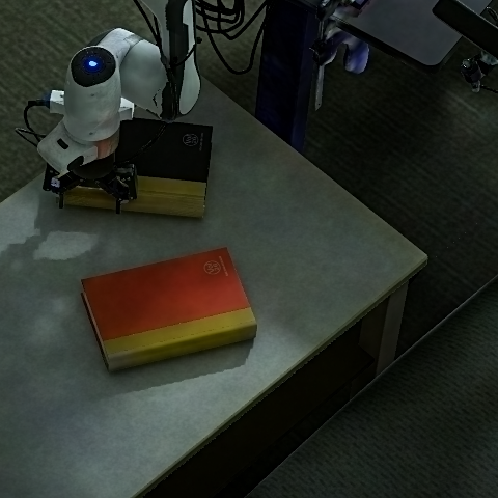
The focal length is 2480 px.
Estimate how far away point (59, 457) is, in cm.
376.3
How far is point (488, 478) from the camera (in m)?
3.831
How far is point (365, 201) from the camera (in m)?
4.675
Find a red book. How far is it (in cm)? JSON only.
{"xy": [116, 305], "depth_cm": 388.9}
